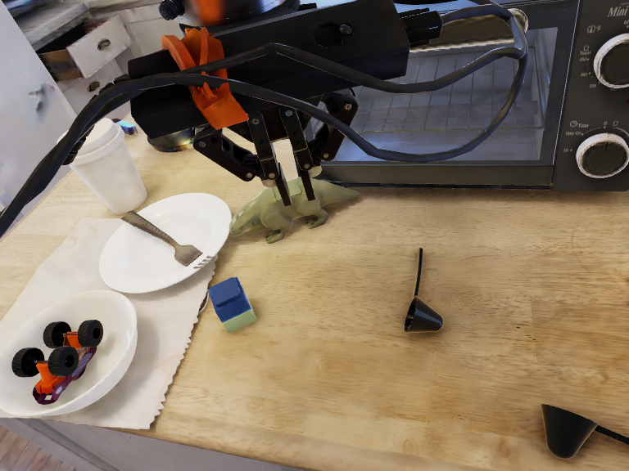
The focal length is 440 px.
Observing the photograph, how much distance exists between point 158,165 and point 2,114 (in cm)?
114.8

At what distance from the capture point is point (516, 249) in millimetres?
445

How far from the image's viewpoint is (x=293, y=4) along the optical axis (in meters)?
0.261

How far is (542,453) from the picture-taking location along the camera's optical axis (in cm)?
31.1

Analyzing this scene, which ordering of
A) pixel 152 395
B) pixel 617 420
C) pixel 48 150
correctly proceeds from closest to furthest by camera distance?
1. pixel 617 420
2. pixel 152 395
3. pixel 48 150

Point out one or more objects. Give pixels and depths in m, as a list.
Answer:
- fork (182, 254): 0.522 m
- orange toy car (75, 359): 0.412 m
- white lidded paper cup (112, 172): 0.596 m
- blue toy brick (227, 294): 0.426 m

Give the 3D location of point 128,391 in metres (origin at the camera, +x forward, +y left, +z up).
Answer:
(0.417, 0.178, -0.149)

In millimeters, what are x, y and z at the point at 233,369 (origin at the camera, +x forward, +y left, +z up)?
(415, 78, -128)

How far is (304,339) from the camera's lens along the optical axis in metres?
0.422

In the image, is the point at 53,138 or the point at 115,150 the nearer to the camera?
the point at 115,150

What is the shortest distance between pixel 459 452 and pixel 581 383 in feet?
0.365

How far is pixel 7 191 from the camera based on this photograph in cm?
151.5

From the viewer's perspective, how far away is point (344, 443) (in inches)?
13.56

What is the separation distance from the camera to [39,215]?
0.696 m

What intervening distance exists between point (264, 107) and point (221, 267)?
12.66 inches

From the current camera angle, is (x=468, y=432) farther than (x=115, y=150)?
No

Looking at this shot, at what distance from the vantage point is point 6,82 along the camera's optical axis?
59.21 inches

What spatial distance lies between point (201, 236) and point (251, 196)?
0.094m
